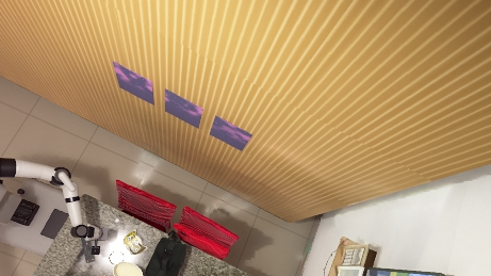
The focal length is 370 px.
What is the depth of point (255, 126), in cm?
170.9
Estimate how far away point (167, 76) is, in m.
1.629
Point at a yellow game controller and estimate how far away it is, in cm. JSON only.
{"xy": [129, 240], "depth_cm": 216.7}
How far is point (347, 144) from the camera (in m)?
1.487
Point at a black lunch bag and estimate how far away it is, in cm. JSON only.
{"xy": [167, 269], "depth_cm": 211.2}
